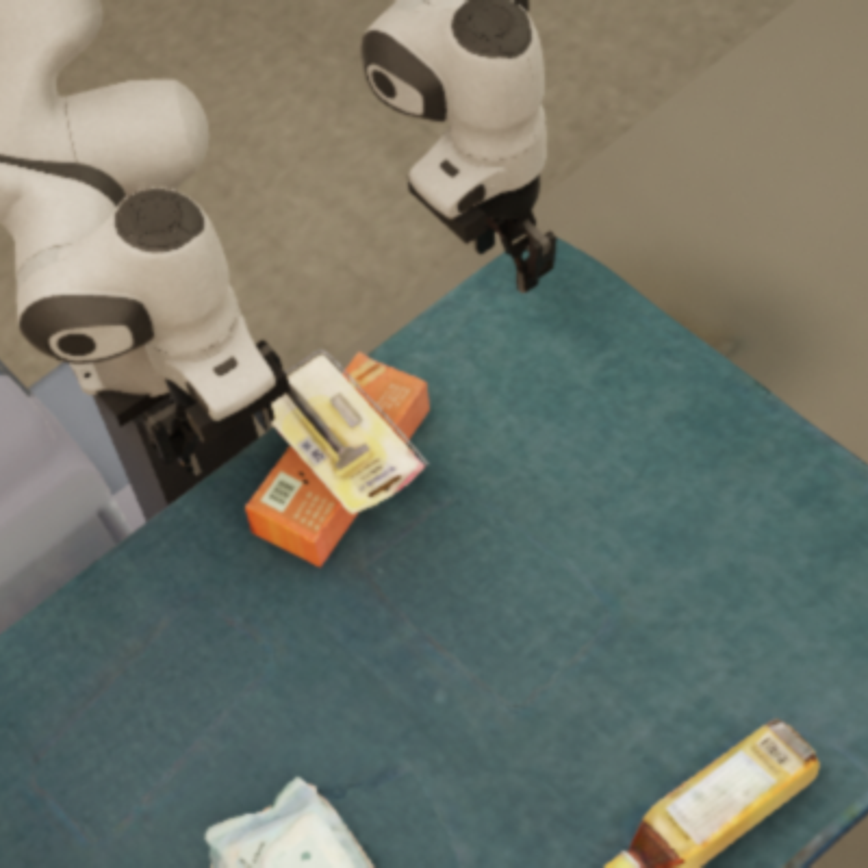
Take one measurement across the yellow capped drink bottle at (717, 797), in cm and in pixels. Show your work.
Real size ≈ 6.5 cm
Endpoints: (698, 772), (744, 833)
Apparent size = sqrt((744 - 698)^2 + (833 - 772)^2) = 76 px
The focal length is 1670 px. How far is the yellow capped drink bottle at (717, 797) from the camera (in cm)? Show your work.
Distance from the camera = focal length * real size / apparent size = 1670 * 6.5 / 76 = 142.8 cm
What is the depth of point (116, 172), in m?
1.620
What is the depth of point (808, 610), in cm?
163.0
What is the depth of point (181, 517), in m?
1.821
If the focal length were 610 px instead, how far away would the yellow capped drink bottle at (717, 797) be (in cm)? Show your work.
Distance from the camera = focal length * real size / apparent size = 610 * 6.5 / 76 = 52.2 cm
